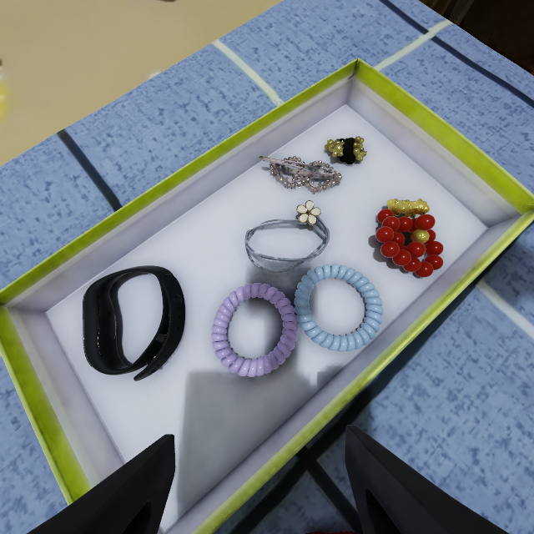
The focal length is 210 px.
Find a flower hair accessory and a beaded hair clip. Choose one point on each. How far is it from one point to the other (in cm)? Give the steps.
Flower hair accessory: at (311, 214), depth ≈ 14.4 cm
Beaded hair clip: at (312, 172), depth ≈ 15.5 cm
Offset across the image ≈ 3.3 cm
Depth offset = 15.5 - 14.4 = 1.1 cm
Straight-line distance = sqrt(offset across the image^2 + depth offset^2) = sqrt(3.3^2 + 1.1^2) = 3.5 cm
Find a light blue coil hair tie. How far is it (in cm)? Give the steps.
Pixel: (345, 341)
Edges: (294, 307), (381, 307)
Span in the image = 381 - 294 = 87 px
Physical span ≈ 5.3 cm
Depth = focal length * physical span / span in the image = 210 * 5.3 / 87 = 12.8 cm
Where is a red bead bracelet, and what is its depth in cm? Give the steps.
Pixel: (424, 235)
Edges: (396, 198), (420, 276)
Span in the image = sqrt((420 - 396)^2 + (276 - 198)^2) = 82 px
Physical span ≈ 5.4 cm
Depth = focal length * physical span / span in the image = 210 * 5.4 / 82 = 13.8 cm
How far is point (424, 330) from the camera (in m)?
0.139
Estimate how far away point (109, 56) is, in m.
0.296
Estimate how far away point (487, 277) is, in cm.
14.7
